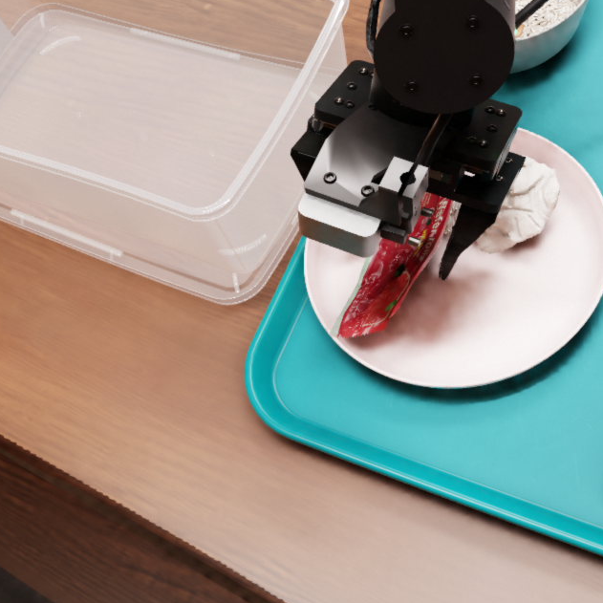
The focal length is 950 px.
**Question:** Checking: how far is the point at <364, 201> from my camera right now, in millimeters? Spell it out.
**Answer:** four hundred sixty-one millimetres

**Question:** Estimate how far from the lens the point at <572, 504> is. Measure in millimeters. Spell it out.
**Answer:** five hundred twenty-four millimetres

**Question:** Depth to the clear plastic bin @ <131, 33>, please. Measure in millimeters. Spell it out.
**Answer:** seven hundred fifty-three millimetres

